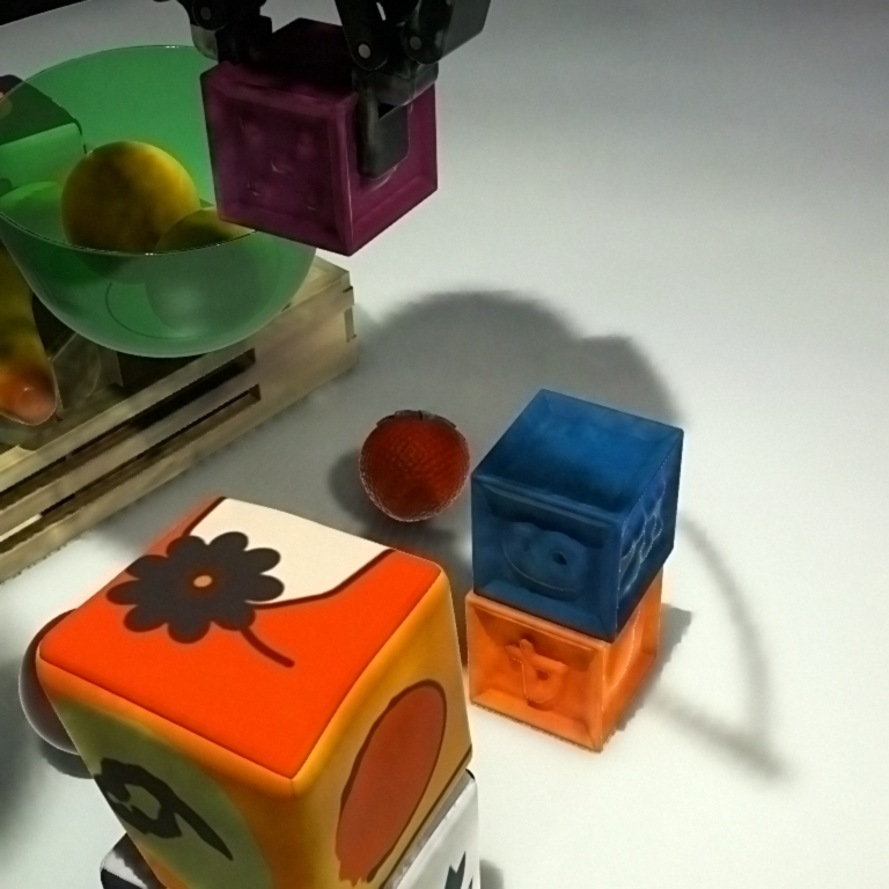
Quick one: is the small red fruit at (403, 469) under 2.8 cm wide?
No.
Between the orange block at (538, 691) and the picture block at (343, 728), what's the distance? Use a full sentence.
A string stretched from the orange block at (538, 691) to the picture block at (343, 728) would measure 19.6 cm.
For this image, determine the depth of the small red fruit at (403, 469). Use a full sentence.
The range from the camera to the small red fruit at (403, 469) is 60.5 cm.
